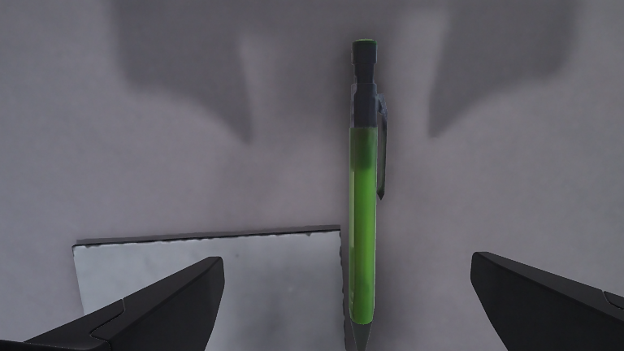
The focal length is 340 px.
Prompt: Looking at this photo, what's the depth of the green pencil at [359, 283] in centimetres? Roughly is fine.
Response: 16 cm.

Prompt: Is it the spot at [260, 311] or the spot at [550, 293] that's closer to the camera?
Response: The spot at [550, 293].

Prompt: I want to know how far the spot at [94, 252] is from the camera. (Unit: centimetres) Roughly is fine.
Response: 16 cm.

Prompt: The spot at [304, 310] is how far from the camera in centimetres? Roughly is fine.
Response: 17 cm.

Prompt: What's the camera depth reading for the spot at [253, 321] in centimetres? Roughly is fine.
Response: 17 cm.

Prompt: Range to the spot at [85, 301] in centimetres? Roughly is fine.
Response: 17 cm.

